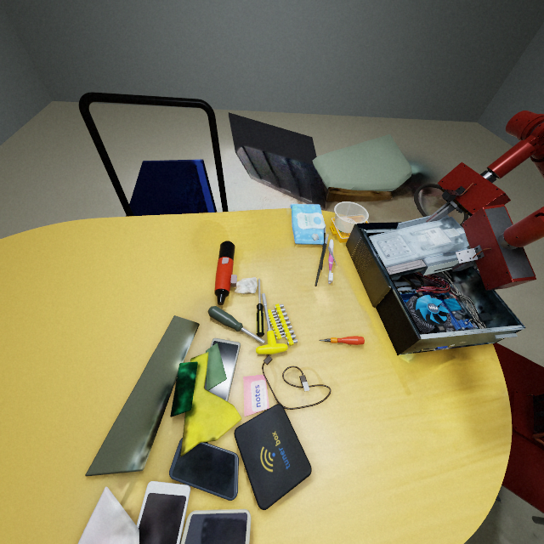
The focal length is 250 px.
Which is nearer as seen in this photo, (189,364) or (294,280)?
(189,364)

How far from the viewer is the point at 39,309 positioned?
0.600 metres

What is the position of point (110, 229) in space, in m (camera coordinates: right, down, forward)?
(-0.512, -0.136, 0.786)

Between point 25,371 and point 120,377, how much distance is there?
19.3cm

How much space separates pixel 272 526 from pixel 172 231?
0.747 metres

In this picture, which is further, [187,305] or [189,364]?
[187,305]

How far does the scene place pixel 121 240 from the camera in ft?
2.496

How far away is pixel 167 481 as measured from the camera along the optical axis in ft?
1.403

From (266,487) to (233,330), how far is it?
304 mm

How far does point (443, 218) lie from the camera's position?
72.3 cm

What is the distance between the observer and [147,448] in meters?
0.444

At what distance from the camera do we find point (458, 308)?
0.681 meters

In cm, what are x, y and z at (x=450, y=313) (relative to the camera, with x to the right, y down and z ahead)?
(48.2, 11.1, 66.8)

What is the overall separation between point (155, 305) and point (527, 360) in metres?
1.524

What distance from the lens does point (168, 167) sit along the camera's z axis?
104.8 centimetres

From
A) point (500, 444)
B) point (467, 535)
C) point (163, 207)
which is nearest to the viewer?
point (467, 535)

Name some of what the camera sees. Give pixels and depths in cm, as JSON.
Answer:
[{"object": "black phone", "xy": [202, 471], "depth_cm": 43.2}, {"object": "silver drive cage", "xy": [427, 239], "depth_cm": 68.9}, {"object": "black box", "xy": [272, 439], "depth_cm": 46.3}, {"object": "dark grey-green screwdriver", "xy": [227, 321], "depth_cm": 59.2}, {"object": "green scrap", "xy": [218, 369], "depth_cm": 53.7}]

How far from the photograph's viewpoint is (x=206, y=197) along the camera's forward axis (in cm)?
115.7
